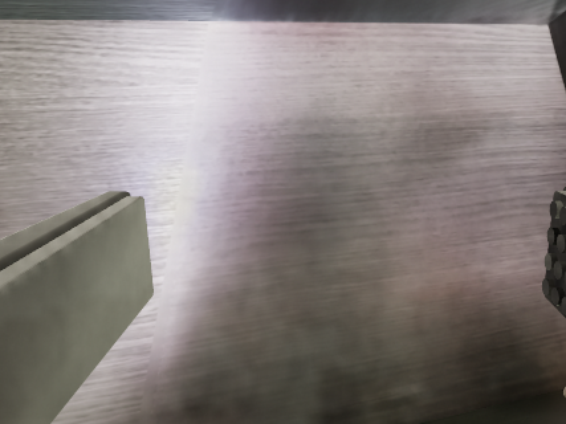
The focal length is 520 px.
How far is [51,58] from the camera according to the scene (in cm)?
36.7

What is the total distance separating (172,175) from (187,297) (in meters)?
0.087

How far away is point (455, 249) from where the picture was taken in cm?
41.2

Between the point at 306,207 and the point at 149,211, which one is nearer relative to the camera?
the point at 149,211

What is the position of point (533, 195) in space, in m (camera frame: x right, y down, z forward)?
(0.217, -0.014, 0.442)

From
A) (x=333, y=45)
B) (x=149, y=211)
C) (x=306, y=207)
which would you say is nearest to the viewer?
(x=149, y=211)

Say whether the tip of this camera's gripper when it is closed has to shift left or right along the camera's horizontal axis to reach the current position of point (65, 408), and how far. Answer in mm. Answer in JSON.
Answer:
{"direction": "left", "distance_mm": 147}

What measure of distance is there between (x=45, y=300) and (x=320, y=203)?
1.099 ft

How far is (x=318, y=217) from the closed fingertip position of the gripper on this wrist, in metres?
0.282

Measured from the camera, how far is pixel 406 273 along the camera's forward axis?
1.304 ft

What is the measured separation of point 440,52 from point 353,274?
21.7cm

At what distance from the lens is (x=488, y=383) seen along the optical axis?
39.4 cm

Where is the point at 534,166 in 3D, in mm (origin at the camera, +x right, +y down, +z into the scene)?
(222, -40, 450)

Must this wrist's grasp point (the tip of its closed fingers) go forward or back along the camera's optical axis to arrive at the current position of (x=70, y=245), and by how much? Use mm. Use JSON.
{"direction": "back", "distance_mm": 39}

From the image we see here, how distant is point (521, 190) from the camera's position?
1.446ft

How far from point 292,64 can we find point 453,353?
0.850ft

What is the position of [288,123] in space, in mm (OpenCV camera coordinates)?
(4, -69, 401)

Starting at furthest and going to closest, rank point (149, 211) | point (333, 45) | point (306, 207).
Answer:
point (333, 45) > point (306, 207) > point (149, 211)

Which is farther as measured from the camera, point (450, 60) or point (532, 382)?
point (450, 60)

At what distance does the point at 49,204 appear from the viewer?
13.62 inches

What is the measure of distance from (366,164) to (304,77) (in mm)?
86

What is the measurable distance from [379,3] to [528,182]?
0.199 metres

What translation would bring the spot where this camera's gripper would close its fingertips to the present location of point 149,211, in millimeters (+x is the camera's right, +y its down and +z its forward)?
(-105, -4, 252)

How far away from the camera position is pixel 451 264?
1.341 feet

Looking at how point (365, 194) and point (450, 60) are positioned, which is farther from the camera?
point (450, 60)

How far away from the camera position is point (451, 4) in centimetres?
43.1

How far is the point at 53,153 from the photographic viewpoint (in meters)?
0.354
